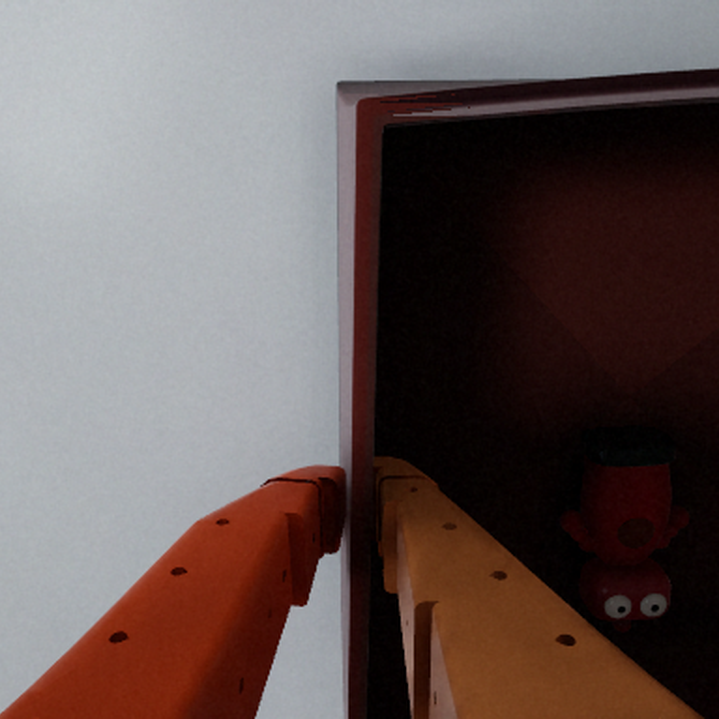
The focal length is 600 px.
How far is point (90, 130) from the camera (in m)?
0.116
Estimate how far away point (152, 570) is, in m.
0.063
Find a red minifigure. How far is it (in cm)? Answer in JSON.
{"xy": [615, 510], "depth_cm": 11.7}
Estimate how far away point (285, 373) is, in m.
0.134
